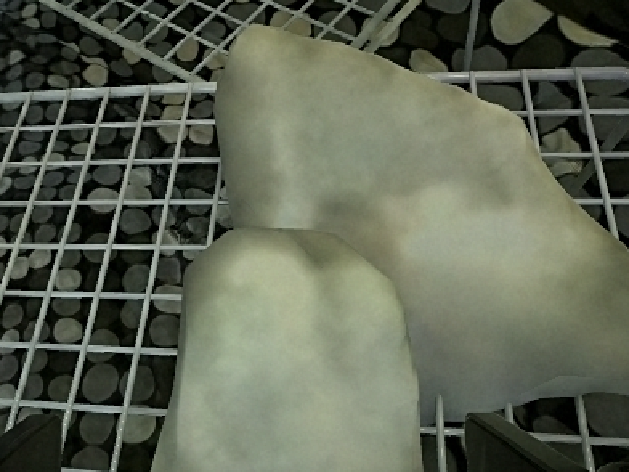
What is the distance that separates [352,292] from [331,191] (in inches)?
2.98

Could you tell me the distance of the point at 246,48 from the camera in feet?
0.814

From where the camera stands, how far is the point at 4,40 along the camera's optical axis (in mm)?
603

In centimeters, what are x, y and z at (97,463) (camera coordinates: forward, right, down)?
(39.8, -16.1, 16.8)

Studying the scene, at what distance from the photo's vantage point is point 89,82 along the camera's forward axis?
56.7 centimetres

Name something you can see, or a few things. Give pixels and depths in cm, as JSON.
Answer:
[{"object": "crumpled white cloth", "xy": [408, 254], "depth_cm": 23.6}, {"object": "white wire rack", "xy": [113, 37], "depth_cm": 39.1}, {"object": "wire shelf", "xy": [89, 92], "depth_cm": 33.2}]

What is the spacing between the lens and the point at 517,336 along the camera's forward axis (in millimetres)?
231

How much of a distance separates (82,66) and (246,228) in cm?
49.3

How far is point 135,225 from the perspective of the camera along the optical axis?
19.09 inches

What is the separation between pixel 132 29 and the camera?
23.36 inches

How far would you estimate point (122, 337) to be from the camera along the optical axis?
441 mm

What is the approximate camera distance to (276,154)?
9.49 inches

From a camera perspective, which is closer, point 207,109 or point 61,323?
point 61,323

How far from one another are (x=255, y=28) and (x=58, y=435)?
0.649 feet

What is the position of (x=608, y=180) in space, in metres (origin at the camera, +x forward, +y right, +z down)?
(0.483, 0.239, -0.046)

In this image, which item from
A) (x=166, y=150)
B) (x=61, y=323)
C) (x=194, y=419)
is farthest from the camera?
(x=166, y=150)

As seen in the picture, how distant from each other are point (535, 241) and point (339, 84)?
0.105m

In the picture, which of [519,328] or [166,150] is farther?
[166,150]
